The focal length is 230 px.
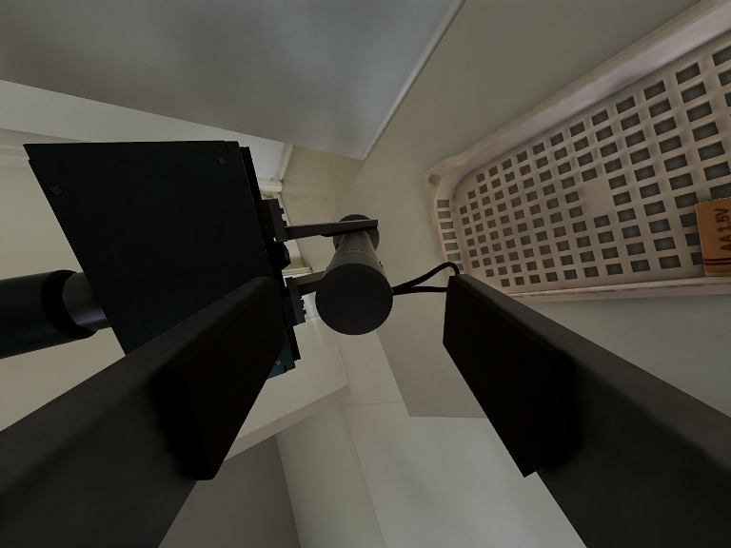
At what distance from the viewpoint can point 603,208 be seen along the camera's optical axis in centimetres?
19.3

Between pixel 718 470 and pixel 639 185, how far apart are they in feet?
0.837

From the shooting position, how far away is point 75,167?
10.4 centimetres

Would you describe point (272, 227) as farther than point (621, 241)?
No

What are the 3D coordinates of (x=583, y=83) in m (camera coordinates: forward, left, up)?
(0.174, -0.165, 0.145)

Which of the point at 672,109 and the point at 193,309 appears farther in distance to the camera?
the point at 672,109

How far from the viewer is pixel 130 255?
0.386 feet

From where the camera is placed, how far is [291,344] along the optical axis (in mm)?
171

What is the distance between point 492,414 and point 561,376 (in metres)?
0.021

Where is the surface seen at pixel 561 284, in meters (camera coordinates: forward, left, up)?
(0.222, -0.189, -0.011)

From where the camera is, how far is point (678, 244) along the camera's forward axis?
0.546 ft

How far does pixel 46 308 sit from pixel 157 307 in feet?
0.144

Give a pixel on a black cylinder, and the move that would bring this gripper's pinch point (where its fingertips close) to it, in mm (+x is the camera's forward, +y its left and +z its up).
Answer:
(355,285), offset (3, 3, 8)

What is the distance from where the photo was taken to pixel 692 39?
0.482 ft

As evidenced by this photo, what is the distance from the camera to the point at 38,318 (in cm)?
11.0

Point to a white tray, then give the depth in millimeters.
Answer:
[661,54], 155 millimeters

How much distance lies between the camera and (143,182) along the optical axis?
0.113 meters

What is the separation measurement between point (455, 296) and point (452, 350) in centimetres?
1.7

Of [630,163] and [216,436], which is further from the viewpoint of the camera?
[630,163]
